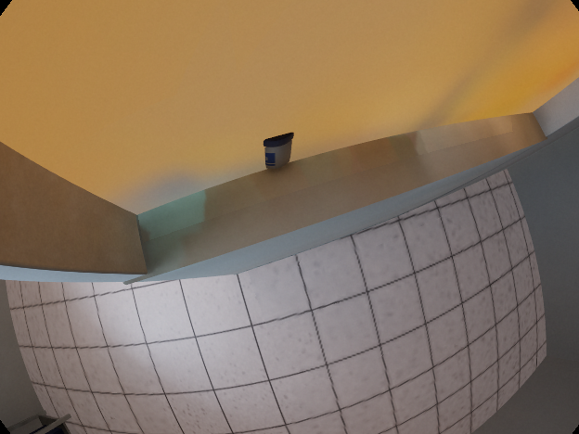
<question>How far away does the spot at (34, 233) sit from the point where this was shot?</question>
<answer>approximately 0.104 m</answer>
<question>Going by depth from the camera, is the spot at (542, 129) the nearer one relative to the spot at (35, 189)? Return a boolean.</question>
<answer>false</answer>
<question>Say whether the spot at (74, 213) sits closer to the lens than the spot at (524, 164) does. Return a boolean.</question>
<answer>true</answer>
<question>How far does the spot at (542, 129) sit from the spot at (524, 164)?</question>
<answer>approximately 1.448 m</answer>
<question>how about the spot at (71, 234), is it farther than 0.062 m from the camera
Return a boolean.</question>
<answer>true</answer>
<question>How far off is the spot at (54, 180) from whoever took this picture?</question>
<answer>approximately 0.135 m</answer>
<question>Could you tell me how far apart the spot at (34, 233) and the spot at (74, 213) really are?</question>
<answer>approximately 0.057 m</answer>
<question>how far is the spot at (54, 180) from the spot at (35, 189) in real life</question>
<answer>approximately 0.027 m</answer>
